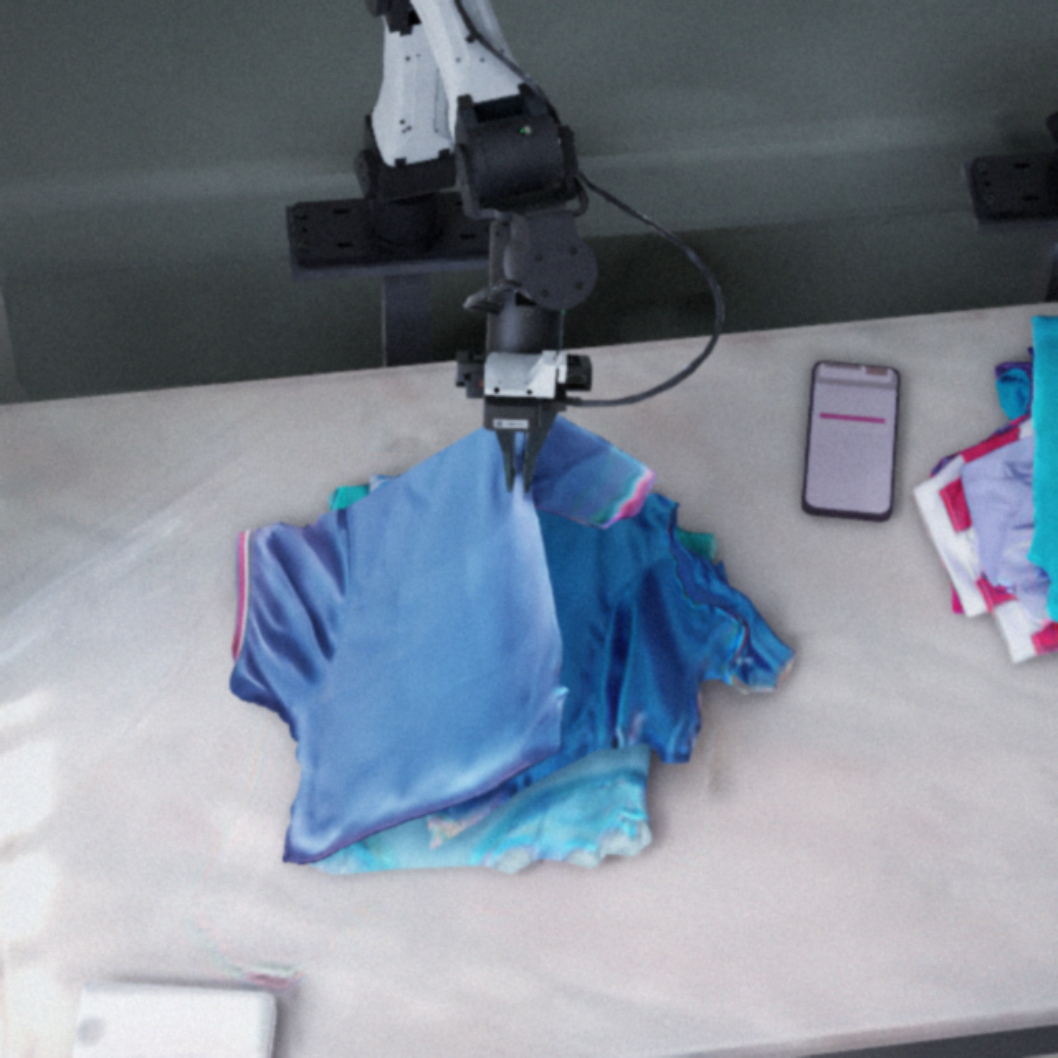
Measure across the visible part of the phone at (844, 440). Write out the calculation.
True size ≈ 7.6 cm
Edges: (807, 437), (895, 444)
Size in pixels = √((895 − 807)² + (444 − 437)²) = 88 px
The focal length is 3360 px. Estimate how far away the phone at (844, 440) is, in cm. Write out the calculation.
Depth = focal length × true size / size in pixels = 3360 × 7.6 / 88 = 290.2 cm
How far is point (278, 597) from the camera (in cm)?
275.7
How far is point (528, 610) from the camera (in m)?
2.555
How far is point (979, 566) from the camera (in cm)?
279.5
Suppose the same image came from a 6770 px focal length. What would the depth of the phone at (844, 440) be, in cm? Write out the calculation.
Depth = focal length × true size / size in pixels = 6770 × 7.6 / 88 = 584.7 cm
